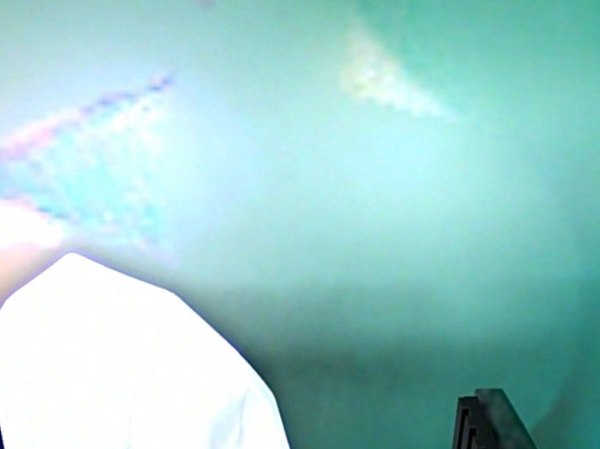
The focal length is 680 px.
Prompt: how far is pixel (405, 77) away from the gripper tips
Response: 8.7cm.

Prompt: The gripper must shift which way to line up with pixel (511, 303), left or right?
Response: Right.

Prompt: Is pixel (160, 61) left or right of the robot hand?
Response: Left.

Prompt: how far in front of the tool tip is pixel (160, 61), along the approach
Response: 6.3cm.

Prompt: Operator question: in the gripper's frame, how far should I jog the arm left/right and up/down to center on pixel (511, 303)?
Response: Right 6.8cm, down 1.2cm.

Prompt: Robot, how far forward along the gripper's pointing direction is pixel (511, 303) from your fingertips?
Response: 5.0cm.

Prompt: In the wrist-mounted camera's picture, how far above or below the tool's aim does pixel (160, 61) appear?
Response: Up 4.7cm.

